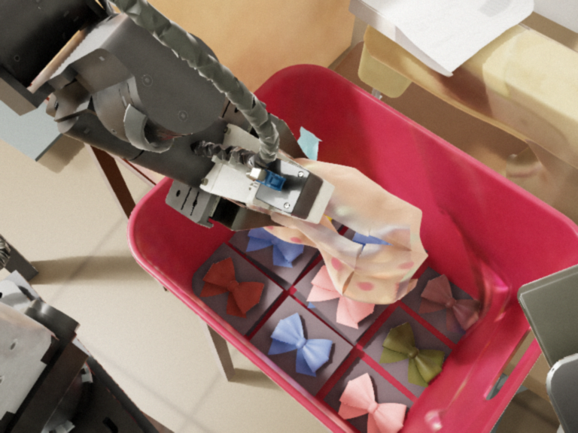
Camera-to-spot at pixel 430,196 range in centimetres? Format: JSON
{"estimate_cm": 63.9}
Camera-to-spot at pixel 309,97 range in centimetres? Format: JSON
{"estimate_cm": 64.7}
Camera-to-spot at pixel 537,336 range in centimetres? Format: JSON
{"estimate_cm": 11.8}
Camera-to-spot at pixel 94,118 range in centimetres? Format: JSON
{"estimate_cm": 36.8}
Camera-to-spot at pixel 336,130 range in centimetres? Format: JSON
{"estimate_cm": 66.4}
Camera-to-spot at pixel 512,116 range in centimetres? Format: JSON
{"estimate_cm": 60.6}
